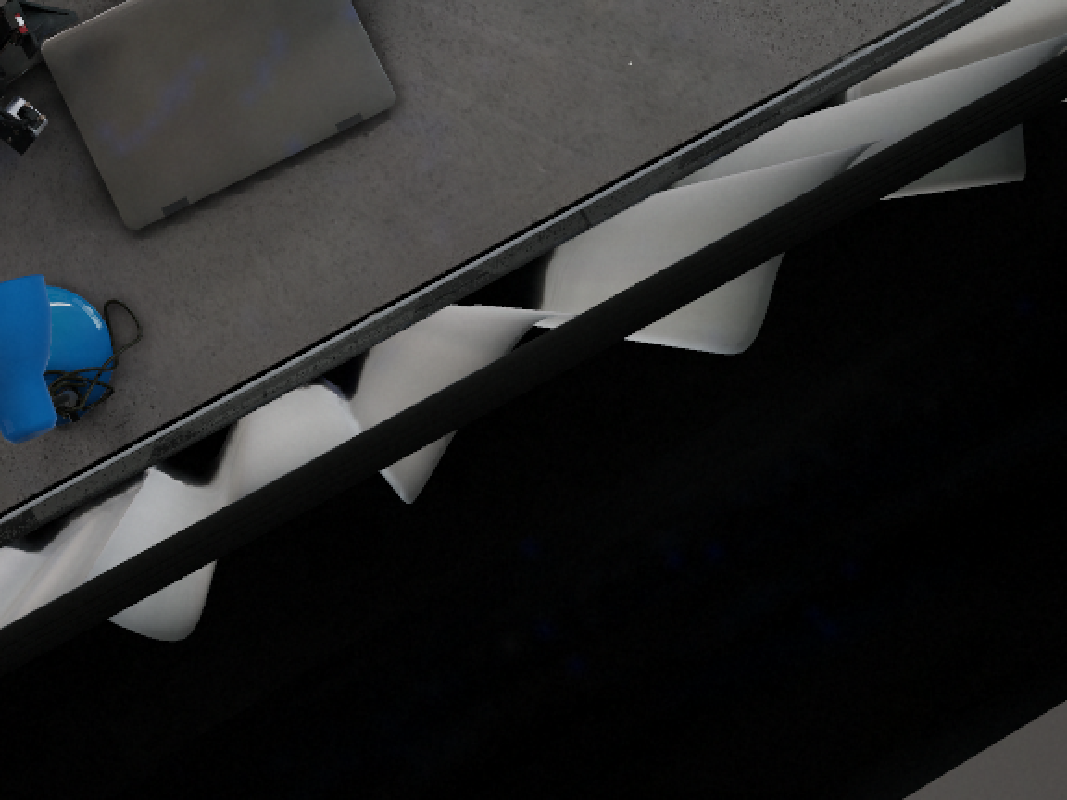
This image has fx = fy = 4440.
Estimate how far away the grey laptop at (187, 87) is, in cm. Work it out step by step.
Physical span ~ 30.3 cm
Endpoints: (83, 138), (353, 8)
Span in pixels = sqrt((353 - 83)**2 + (138 - 8)**2) = 300 px
Distance from the camera = focal length * physical span / span in pixels = 4440 * 30.3 / 300 = 448.4 cm
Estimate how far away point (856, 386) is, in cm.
476.8
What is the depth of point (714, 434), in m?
5.200
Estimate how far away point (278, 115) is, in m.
4.492
